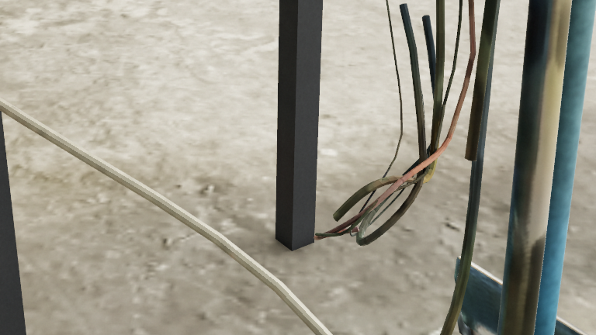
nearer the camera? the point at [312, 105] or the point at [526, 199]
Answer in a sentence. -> Between the point at [312, 105] and the point at [526, 199], the lens is nearest to the point at [526, 199].
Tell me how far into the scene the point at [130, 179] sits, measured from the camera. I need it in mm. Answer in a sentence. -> The distance between the lens and the point at [130, 179] is 571 mm.
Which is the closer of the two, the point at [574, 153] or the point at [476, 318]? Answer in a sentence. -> Looking at the point at [574, 153] and the point at [476, 318], what sits nearer the lens is the point at [574, 153].
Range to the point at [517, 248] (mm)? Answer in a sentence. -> In camera coordinates, the point at [517, 248] has a depth of 945 mm.
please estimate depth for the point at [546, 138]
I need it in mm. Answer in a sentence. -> In camera coordinates, the point at [546, 138] has a depth of 896 mm.
